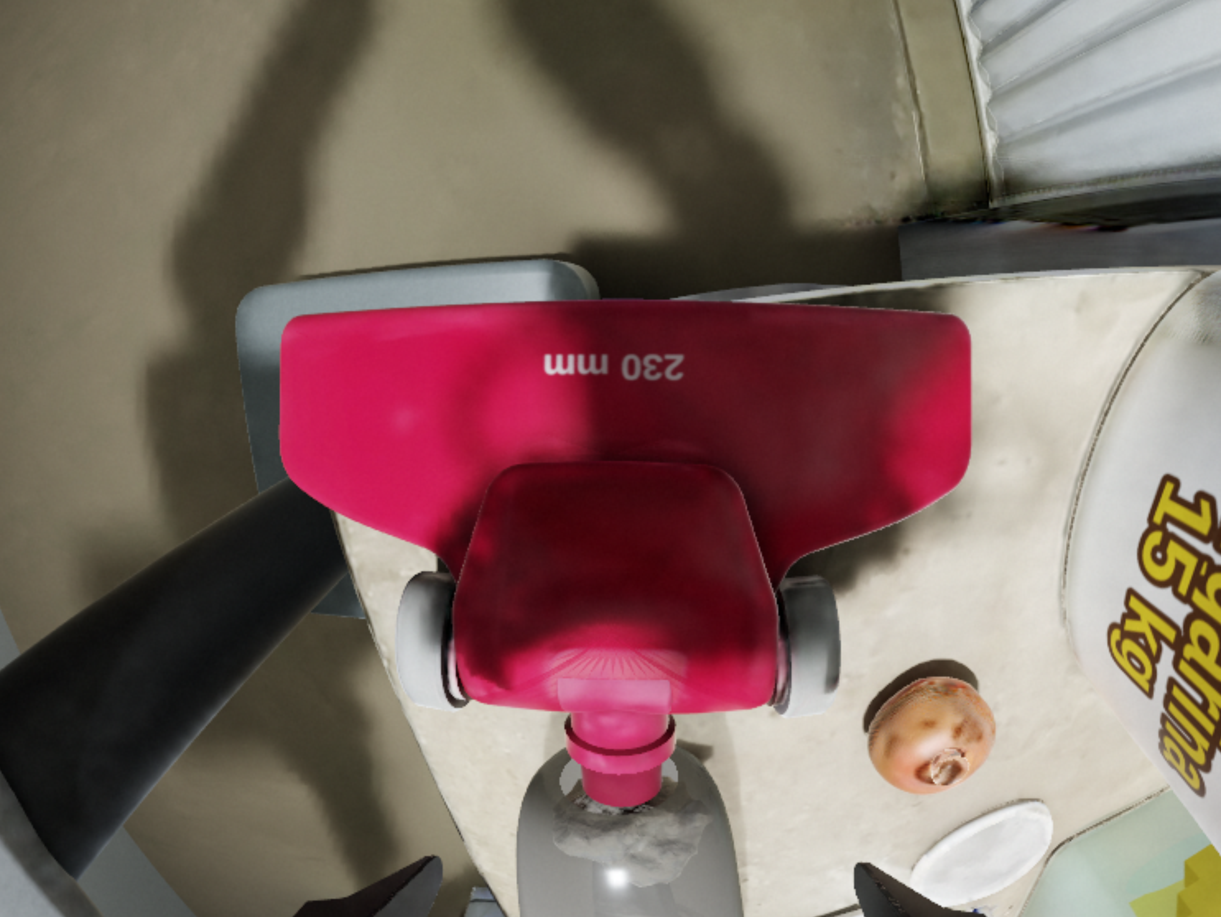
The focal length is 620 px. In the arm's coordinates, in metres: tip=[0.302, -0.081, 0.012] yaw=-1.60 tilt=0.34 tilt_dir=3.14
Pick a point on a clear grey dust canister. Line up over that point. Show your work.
Clear grey dust canister: at (608, 911)
Where the gripper would land: (649, 696)
Error right in the picture ~ -0.013 m
Error up in the picture ~ -0.058 m
Picture right, in the arm's axes = (cos(yaw), sin(yaw)) = (cos(-1.60), sin(-1.60)) = (-0.029, -1.000)
Picture up, in the arm's axes = (-sin(yaw), cos(yaw)) = (1.000, -0.029)
Move = error right * picture right + error up * picture up = -0.013 * (-0.029, -1.000) + (-0.058) * (1.000, -0.029) = (-0.058, 0.015) m
New position = tip + move = (0.302, -0.081) + (-0.058, 0.015) = (0.244, -0.066) m
Length of the move = sqrt((-0.058)**2 + 0.015**2) = 0.060 m
Lined up to begin with (within 0.02 m)? 0.060 >= 0.02, so no
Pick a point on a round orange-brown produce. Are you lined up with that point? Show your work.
Round orange-brown produce: at (940, 716)
Where the gripper would land: (649, 696)
Error right in the picture ~ 0.107 m
Error up in the picture ~ -0.034 m
Picture right, in the arm's axes = (cos(yaw), sin(yaw)) = (cos(-1.60), sin(-1.60)) = (-0.029, -1.000)
Picture up, in the arm's axes = (-sin(yaw), cos(yaw)) = (1.000, -0.029)
Move = error right * picture right + error up * picture up = 0.107 * (-0.029, -1.000) + (-0.034) * (1.000, -0.029) = (-0.037, -0.106) m
New position = tip + move = (0.302, -0.081) + (-0.037, -0.106) = (0.265, -0.187) m
Length of the move = sqrt((-0.037)**2 + (-0.106)**2) = 0.112 m
Lined up (within 0.02 m)? 0.112 >= 0.02, so no
